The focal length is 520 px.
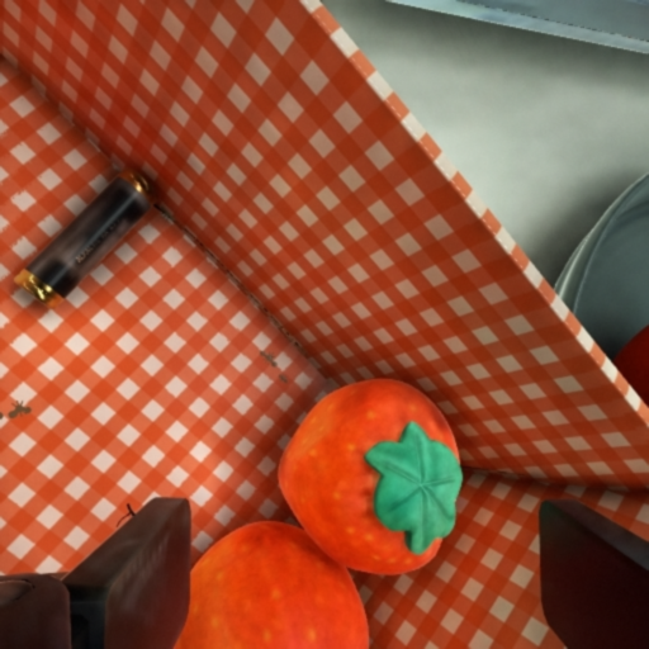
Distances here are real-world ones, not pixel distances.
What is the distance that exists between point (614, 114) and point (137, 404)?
0.904 feet

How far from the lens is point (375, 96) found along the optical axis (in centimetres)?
10.5

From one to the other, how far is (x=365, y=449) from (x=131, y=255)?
10.0cm

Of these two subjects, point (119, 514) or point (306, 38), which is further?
point (119, 514)

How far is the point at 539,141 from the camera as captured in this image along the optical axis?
9.98 inches

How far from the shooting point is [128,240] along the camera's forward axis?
0.17 m

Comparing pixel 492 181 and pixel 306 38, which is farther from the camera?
pixel 492 181

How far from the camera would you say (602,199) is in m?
0.27

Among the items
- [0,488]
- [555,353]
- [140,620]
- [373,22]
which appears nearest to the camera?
[140,620]

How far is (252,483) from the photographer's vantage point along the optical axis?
0.18 m

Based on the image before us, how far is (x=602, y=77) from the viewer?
27.3 centimetres

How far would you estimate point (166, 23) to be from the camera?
120 millimetres

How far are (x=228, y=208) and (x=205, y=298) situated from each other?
0.04 meters

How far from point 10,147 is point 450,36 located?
191mm

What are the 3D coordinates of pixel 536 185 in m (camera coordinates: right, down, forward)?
(0.103, -0.067, 0.251)

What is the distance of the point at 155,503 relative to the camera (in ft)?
0.29

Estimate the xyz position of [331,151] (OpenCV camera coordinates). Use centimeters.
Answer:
(0.2, -4.0, 12.1)
